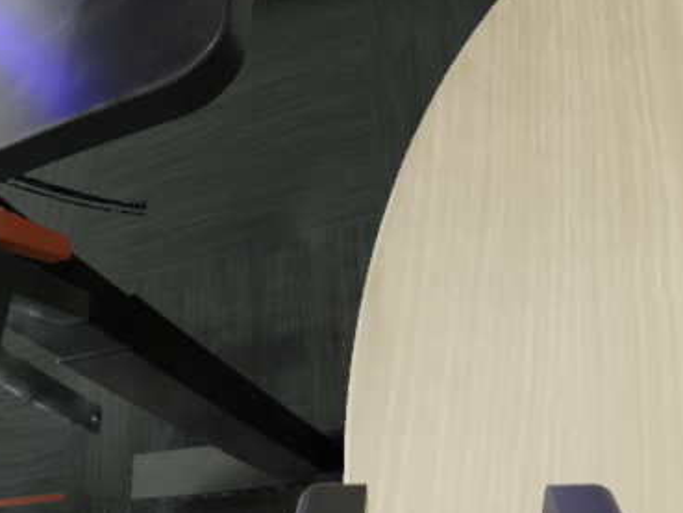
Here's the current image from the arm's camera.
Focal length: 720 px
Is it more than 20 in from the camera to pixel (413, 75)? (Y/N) Y
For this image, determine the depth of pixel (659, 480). ~8.4 in
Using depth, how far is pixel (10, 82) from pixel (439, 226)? ~6.9 in
